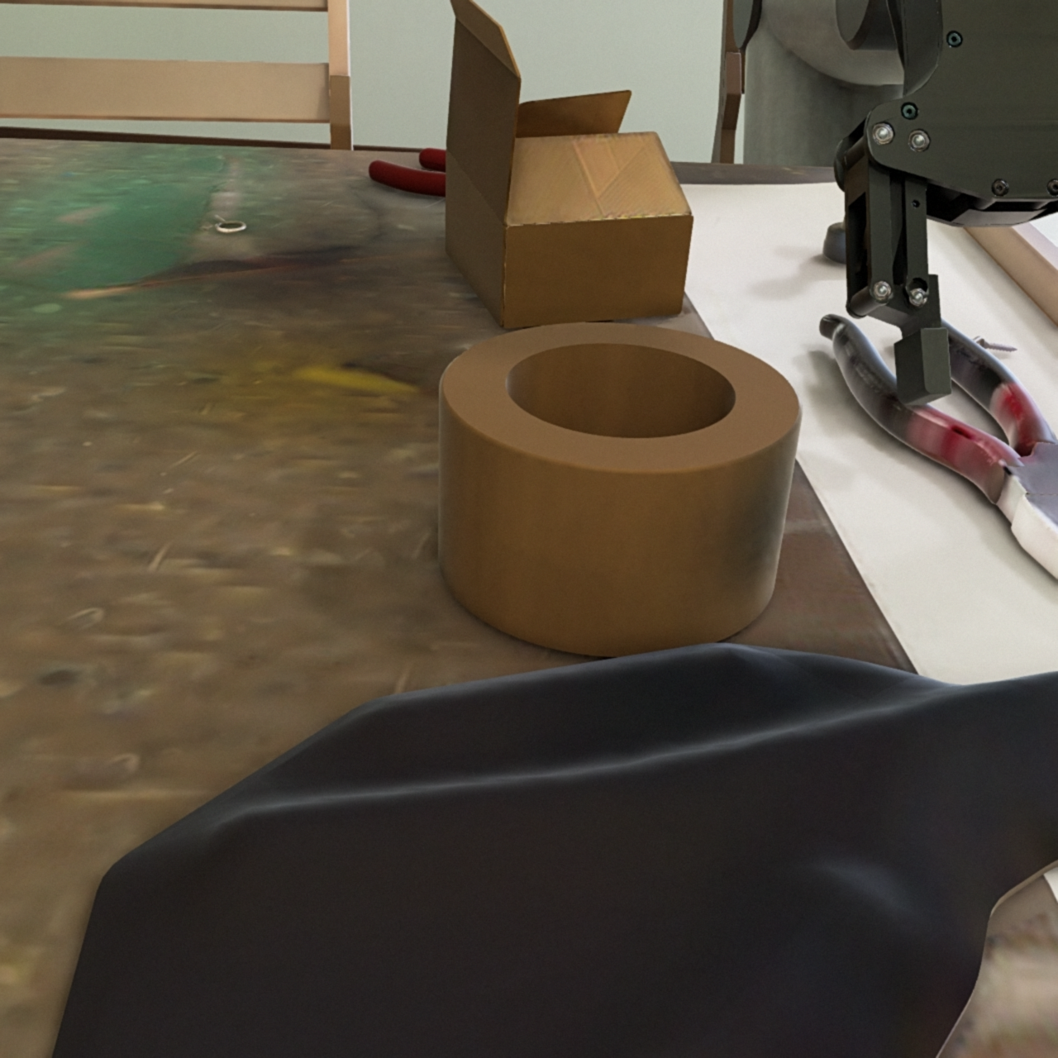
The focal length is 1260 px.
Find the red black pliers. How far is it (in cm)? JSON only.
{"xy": [1032, 460], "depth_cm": 34.7}
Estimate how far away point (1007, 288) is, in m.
0.515
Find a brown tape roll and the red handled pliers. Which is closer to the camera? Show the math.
Brown tape roll: pixel (648, 472), depth ~ 26.0 cm
Red handled pliers: pixel (417, 185), depth ~ 59.4 cm
Compare the depths: 26.0 < 59.4
Closer to the camera: brown tape roll
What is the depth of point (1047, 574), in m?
0.323
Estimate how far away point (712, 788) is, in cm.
22.5
